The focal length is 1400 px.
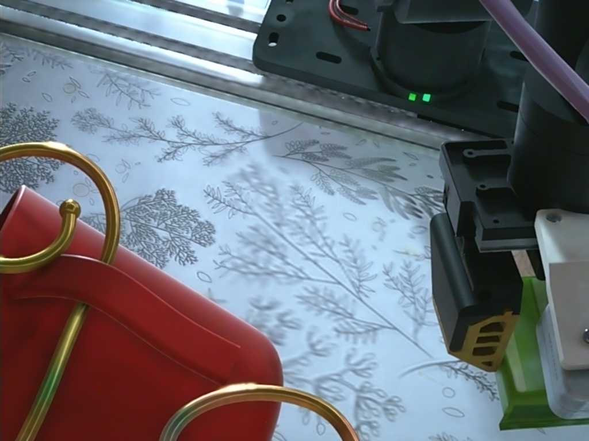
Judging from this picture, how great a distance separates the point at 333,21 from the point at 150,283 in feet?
1.65

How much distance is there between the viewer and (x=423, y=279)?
2.513ft

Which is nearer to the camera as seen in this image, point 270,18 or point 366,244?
point 366,244

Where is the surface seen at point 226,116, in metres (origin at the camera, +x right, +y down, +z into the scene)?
(-0.040, -0.061, 0.818)

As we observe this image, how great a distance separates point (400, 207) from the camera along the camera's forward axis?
79.1 centimetres

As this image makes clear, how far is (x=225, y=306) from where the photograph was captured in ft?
2.46

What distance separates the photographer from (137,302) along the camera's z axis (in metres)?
0.33

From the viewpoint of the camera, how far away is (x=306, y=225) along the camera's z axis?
30.72 inches

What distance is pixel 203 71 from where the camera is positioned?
0.84m

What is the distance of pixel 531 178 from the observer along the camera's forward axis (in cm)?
54.0

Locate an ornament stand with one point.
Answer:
[284, 394]

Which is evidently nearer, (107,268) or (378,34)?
(107,268)

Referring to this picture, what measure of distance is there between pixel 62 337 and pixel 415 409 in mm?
425

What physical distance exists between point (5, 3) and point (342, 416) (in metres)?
0.61

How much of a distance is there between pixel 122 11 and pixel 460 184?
0.36m

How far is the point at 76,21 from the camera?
0.86m

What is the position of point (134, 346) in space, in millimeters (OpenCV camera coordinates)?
(-40, 31, 346)

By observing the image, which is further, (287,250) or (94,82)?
(94,82)
